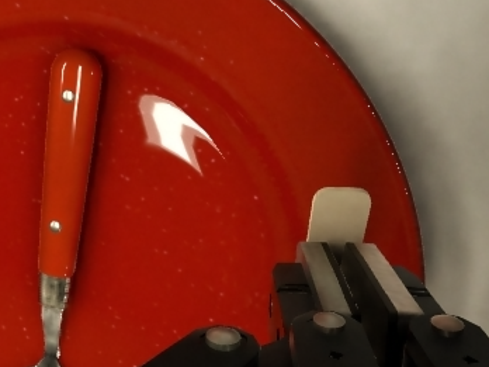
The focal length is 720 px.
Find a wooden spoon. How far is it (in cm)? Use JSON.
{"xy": [333, 215], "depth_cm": 15.6}
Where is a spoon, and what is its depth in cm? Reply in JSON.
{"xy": [66, 123], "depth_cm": 25.9}
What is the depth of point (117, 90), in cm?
26.4
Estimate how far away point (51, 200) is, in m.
0.267
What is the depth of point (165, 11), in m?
0.238
